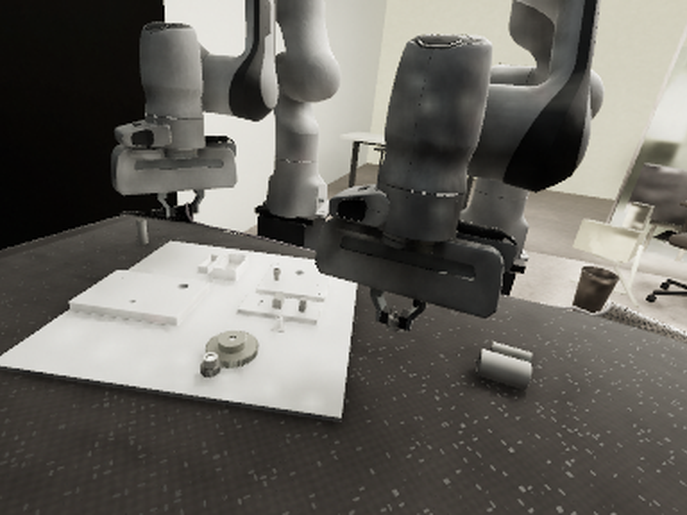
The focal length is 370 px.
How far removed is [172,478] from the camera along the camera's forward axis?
0.311m

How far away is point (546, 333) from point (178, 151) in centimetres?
65.2

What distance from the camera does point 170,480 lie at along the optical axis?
1.013 feet

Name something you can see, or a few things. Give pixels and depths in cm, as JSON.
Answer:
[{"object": "thick grey cylinder", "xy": [517, 371], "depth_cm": 45.0}, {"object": "large grey gear", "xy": [224, 347], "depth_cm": 43.7}, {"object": "white task board", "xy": [124, 312], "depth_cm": 49.3}]

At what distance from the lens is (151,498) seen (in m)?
0.294

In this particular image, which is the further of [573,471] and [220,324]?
[220,324]

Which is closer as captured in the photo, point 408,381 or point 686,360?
point 408,381

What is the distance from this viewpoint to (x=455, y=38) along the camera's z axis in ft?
0.991

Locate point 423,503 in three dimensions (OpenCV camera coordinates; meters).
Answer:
(0.067, 0.209, 0.318)

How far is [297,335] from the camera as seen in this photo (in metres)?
0.505

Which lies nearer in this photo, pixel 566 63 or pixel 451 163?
pixel 451 163

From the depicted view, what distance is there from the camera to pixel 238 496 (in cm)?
30.4

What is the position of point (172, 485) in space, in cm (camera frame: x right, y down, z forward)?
(-14.0, 18.8, 30.5)

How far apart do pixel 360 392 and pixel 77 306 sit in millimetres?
392

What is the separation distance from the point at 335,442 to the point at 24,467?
0.263m

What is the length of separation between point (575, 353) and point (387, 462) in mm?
359

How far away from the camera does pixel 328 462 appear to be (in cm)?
34.3

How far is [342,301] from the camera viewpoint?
60.1 centimetres
